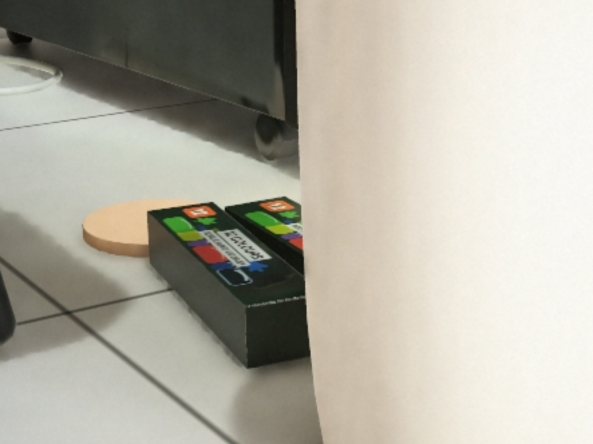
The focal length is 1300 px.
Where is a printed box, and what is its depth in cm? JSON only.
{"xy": [184, 240], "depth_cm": 70.6}
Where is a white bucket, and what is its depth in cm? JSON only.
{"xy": [494, 154], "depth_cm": 42.7}
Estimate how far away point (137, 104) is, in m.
1.153
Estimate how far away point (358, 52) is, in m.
0.443
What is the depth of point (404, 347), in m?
0.464
